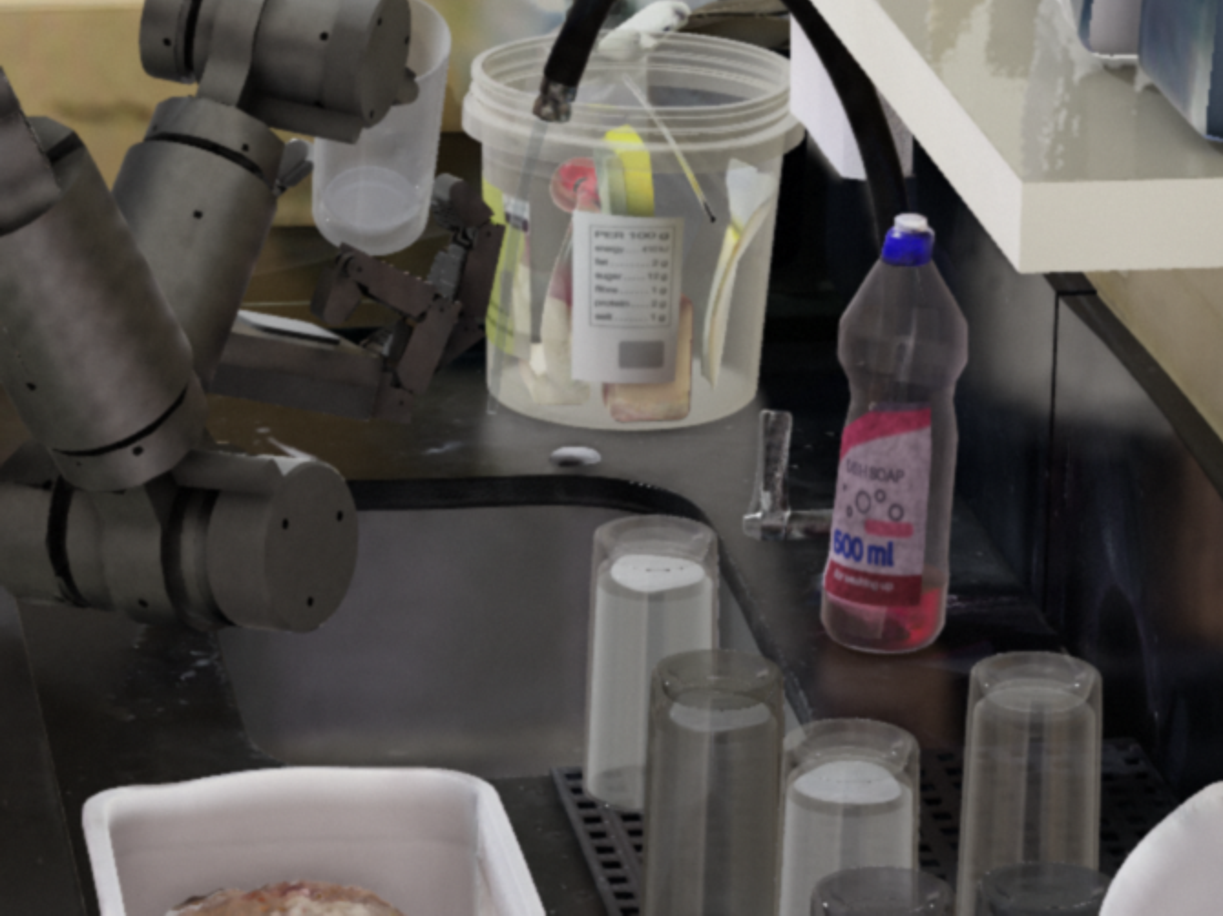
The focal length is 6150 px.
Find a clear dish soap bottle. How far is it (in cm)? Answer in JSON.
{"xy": [882, 433], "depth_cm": 304.7}
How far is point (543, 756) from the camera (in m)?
3.36
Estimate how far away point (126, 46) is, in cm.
368.8
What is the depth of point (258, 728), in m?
3.33
